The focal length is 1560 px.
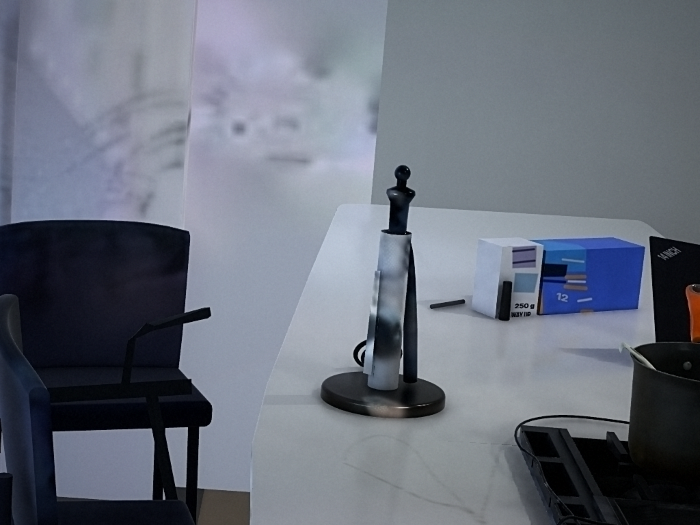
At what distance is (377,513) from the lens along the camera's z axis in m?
1.712

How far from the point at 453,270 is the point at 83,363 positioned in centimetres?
75.7

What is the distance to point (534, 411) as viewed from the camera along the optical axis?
2.153 meters

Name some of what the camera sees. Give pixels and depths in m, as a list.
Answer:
- small black cylinder [505,290]: 2.672 m
- white carton [519,256]: 2.693 m
- thin black cable [576,517]: 1.517 m
- blue box [568,266]: 2.755 m
- stove grate [612,442]: 1.944 m

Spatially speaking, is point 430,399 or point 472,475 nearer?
point 472,475

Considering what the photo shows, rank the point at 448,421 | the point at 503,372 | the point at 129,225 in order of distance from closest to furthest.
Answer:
the point at 448,421, the point at 503,372, the point at 129,225

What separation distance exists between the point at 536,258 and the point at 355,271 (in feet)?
1.392

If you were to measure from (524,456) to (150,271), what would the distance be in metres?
1.372

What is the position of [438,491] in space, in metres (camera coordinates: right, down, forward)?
(0.102, 0.263, 1.798)

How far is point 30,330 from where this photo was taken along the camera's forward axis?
3.053m

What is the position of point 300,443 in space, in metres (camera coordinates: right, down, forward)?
(-0.061, 0.224, 1.928)

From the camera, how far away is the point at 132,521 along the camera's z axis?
230.8 centimetres

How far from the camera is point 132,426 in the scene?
2887mm

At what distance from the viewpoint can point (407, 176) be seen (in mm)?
2080

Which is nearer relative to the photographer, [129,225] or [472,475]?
[472,475]

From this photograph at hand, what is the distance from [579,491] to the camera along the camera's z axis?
1758mm

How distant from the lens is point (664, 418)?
5.854 ft

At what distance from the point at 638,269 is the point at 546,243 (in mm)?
187
